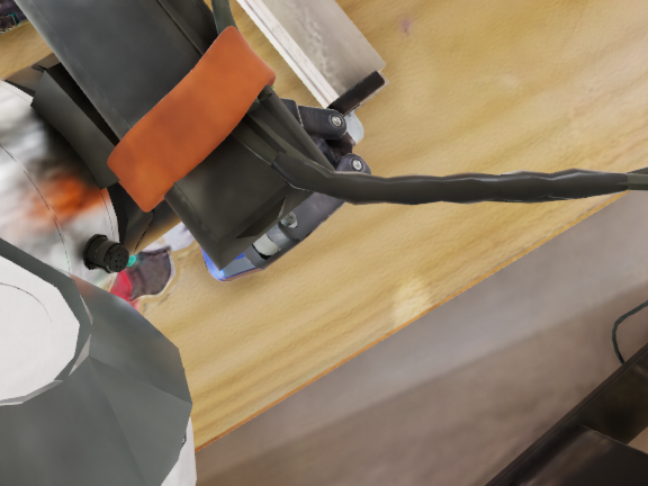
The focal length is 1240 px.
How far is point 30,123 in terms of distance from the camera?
1.212ft

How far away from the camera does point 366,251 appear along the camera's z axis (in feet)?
1.904

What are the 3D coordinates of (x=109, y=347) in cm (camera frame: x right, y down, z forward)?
(-4.8, 2.3, 27.5)

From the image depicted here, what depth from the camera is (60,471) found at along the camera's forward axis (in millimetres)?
254

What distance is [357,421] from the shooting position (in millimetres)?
1521

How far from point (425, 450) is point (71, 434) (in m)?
1.303

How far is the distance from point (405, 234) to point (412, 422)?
38.40 inches

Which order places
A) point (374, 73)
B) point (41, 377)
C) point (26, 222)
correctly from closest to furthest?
point (41, 377) < point (26, 222) < point (374, 73)

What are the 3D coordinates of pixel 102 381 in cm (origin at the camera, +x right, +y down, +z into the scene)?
(-4.8, 3.0, 26.6)

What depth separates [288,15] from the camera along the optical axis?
1.711 feet

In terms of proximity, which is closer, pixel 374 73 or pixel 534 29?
pixel 374 73

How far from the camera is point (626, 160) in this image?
593mm

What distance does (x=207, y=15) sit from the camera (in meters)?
0.349

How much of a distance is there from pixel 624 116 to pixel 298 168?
299mm

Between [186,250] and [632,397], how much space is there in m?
1.005

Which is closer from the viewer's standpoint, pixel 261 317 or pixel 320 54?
pixel 320 54

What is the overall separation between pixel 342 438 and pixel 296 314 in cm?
96.5

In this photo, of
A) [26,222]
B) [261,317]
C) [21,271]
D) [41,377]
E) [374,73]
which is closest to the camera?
[41,377]

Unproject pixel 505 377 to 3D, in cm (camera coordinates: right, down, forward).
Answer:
(22.6, 16.7, 154.1)

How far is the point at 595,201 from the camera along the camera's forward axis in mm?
592

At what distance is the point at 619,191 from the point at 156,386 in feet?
0.510

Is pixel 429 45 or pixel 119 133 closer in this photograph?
pixel 119 133

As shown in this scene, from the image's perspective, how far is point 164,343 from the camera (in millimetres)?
296
